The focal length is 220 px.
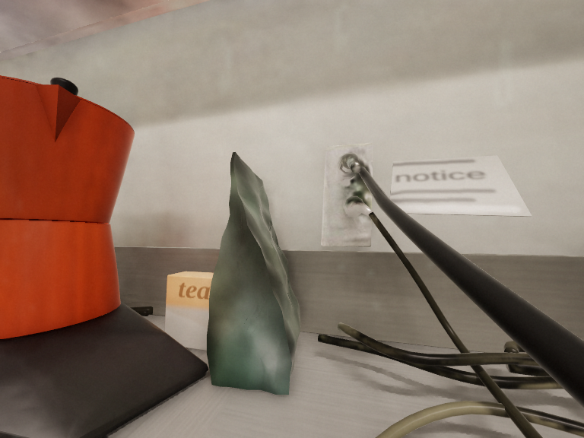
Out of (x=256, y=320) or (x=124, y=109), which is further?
(x=124, y=109)

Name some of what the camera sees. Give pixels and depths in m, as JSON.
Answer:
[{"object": "black power cable", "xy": [515, 322], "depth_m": 0.043}, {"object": "green coffee bag", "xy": [241, 292], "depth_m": 0.172}]

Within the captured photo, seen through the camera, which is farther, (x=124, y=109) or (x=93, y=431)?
(x=124, y=109)

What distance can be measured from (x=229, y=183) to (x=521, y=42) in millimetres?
386

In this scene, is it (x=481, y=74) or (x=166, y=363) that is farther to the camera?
(x=481, y=74)

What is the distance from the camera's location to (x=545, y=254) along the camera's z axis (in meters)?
0.227

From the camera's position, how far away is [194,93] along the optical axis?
1.151 feet

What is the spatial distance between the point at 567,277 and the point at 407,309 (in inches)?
5.70

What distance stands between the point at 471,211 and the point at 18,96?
0.968 ft

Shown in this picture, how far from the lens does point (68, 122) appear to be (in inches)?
6.32

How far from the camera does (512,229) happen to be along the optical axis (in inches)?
9.28

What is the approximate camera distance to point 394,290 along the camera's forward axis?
0.243 metres

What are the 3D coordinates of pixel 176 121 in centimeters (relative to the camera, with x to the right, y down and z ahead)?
(-18.7, -15.7, 35.5)

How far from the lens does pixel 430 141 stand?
10.32 inches

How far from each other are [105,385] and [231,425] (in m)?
0.081

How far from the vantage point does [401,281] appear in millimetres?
241

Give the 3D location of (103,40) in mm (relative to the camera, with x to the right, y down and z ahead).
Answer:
(-352, -332, 411)

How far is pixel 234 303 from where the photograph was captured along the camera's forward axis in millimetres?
171
